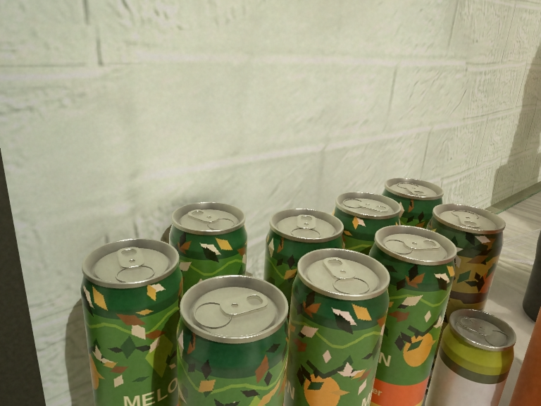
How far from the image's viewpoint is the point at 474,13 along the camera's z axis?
52.0cm

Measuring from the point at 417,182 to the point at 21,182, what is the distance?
0.32m

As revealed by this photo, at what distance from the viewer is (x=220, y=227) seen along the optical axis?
284 mm

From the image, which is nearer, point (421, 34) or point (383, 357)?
point (383, 357)

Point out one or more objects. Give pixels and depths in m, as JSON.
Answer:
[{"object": "green drink can", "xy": [225, 352], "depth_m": 0.180}]

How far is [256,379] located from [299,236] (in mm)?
110

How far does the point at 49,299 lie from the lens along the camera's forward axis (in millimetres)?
275

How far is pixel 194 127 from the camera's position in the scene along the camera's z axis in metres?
0.31

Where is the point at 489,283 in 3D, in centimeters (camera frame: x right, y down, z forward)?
(16.1, 5.9, 31.6)

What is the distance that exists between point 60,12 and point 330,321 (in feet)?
0.70

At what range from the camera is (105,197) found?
0.28 metres

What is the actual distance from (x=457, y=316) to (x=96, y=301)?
0.791 feet

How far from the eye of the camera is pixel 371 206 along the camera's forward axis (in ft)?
1.08

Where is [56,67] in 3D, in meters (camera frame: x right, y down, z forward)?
(-0.117, -0.074, 0.235)

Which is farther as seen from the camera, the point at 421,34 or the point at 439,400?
the point at 421,34

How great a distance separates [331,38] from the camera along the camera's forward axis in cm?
37.0

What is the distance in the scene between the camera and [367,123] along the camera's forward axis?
444 millimetres

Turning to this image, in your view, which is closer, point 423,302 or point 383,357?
point 423,302
